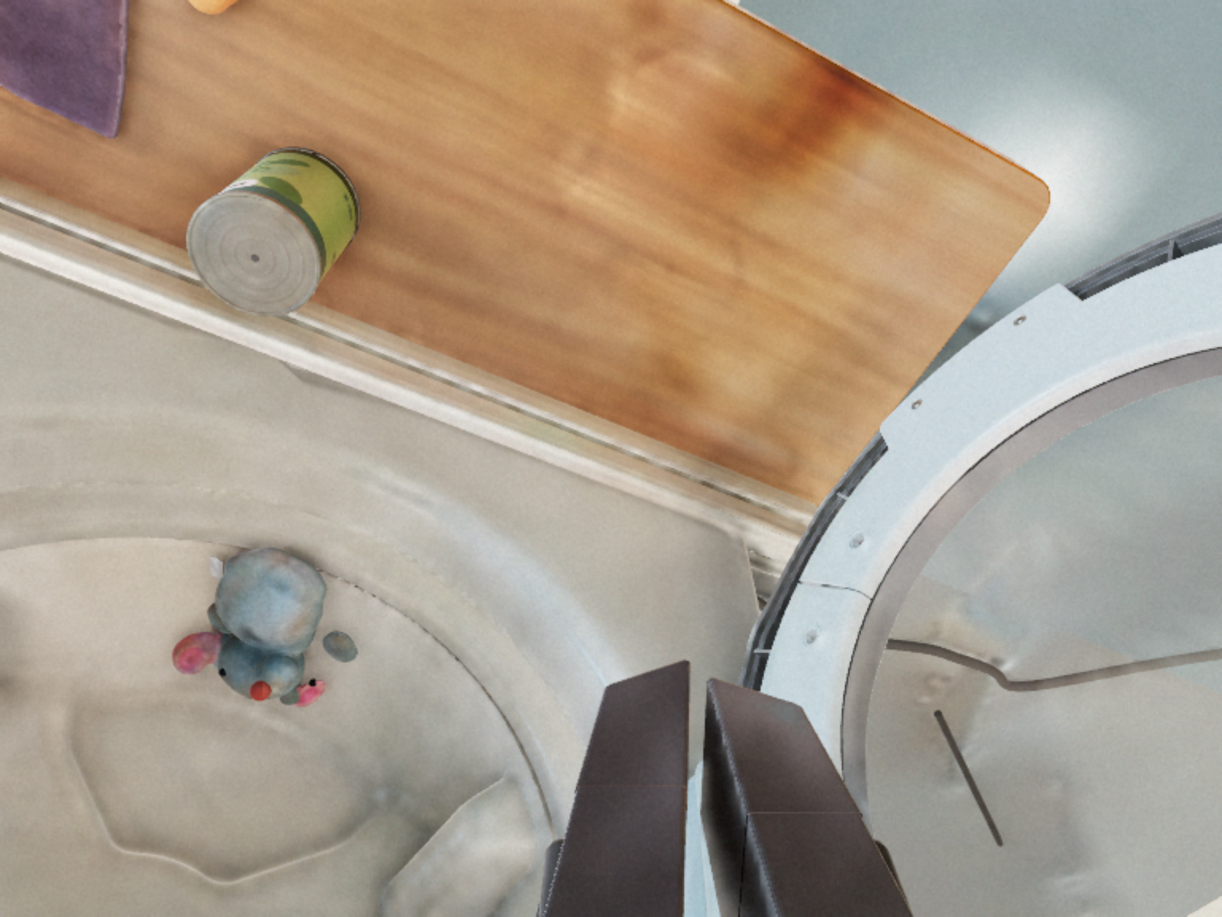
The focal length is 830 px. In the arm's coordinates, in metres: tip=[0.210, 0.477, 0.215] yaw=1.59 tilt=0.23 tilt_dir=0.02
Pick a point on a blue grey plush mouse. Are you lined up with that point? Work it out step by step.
Blue grey plush mouse: pixel (271, 604)
Spot straight below the gripper: (641, 202)
Offset right in the image: about -0.128 m
Offset up in the image: about -0.099 m
Image right, in the arm's axes = (cos(yaw), sin(yaw)) = (cos(1.59), sin(1.59)) = (-0.019, 1.000)
Image up, in the arm's axes = (-sin(yaw), cos(yaw)) = (-1.000, -0.019)
Move = offset right * image right + offset up * image up = -0.128 * (-0.019, 1.000) + (-0.099) * (-1.000, -0.019) = (0.101, -0.126) m
New position = tip + move = (0.210, 0.477) + (0.101, -0.126) = (0.311, 0.351) m
Length of the move = sqrt(0.101^2 + (-0.126)^2) = 0.161 m
Lined up (within 0.02 m)? 0.161 >= 0.02, so no
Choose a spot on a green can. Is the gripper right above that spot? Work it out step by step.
Green can: pixel (264, 217)
Spot straight below the gripper: (641, 202)
Offset right in the image: about -0.125 m
Offset up in the image: about 0.013 m
Image right, in the arm's axes = (cos(yaw), sin(yaw)) = (cos(1.59), sin(1.59)) = (-0.019, 1.000)
Image up, in the arm's axes = (-sin(yaw), cos(yaw)) = (-1.000, -0.019)
Move = offset right * image right + offset up * image up = -0.125 * (-0.019, 1.000) + 0.013 * (-1.000, -0.019) = (-0.011, -0.125) m
New position = tip + move = (0.210, 0.477) + (-0.011, -0.125) = (0.199, 0.352) m
Length of the move = sqrt((-0.011)^2 + (-0.125)^2) = 0.125 m
Lined up (within 0.02 m)? 0.125 >= 0.02, so no
